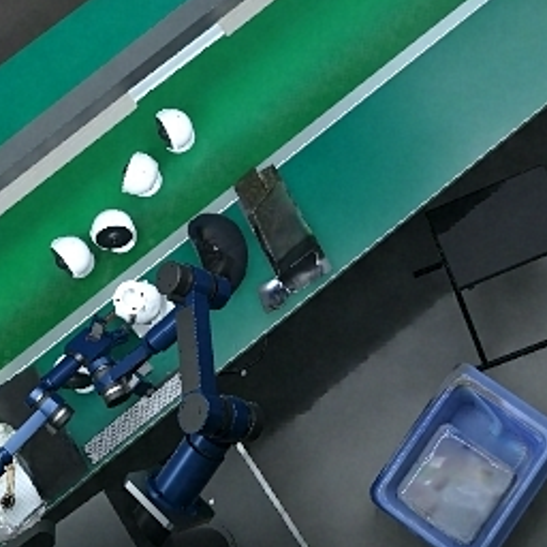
Query: The surface at [11, 11] is it farther from camera than the blue plastic crate at [451, 496]? True or false?
Result: True.
Query: The surface at [483, 434] is it farther from camera than the surface at [543, 67]? True or false?
Result: True.
Query: The surface at [342, 494] is it farther from camera than the surface at [67, 545]? True or false?
Result: True.
Query: What is the distance between the camera and the surface at [54, 223] (m)?
Result: The distance between the lens and the surface at [54, 223] is 2.89 meters.
Query: Distance of the surface at [454, 342] from the lens (m)?
Result: The surface at [454, 342] lies at roughly 3.28 meters from the camera.
Query: From the surface at [342, 494], how far is the blue plastic crate at [451, 496] (m)?
Result: As the crow flies, the surface at [342, 494] to the blue plastic crate at [451, 496] is 0.40 meters.
Query: Q: distance between the surface at [54, 223] and the surface at [67, 545] (m)?
Result: A straight line from the surface at [54, 223] to the surface at [67, 545] would be 1.10 meters long.
